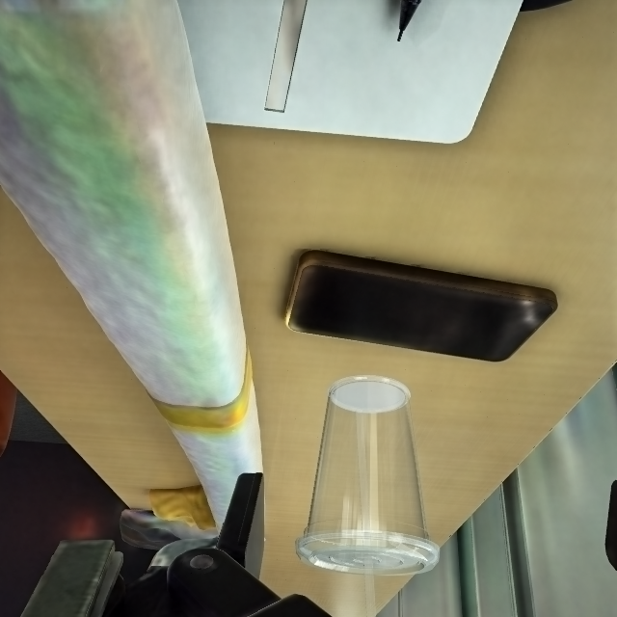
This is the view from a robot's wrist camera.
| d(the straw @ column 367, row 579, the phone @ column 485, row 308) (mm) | 192 |
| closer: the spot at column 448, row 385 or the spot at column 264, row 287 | spot at column 264, row 287 |
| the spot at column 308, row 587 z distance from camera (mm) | 1353 |
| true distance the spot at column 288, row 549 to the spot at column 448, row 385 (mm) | 669 |
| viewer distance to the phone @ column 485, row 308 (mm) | 340 |
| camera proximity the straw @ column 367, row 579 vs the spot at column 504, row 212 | spot at column 504, row 212 |
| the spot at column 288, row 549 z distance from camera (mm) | 1000 |
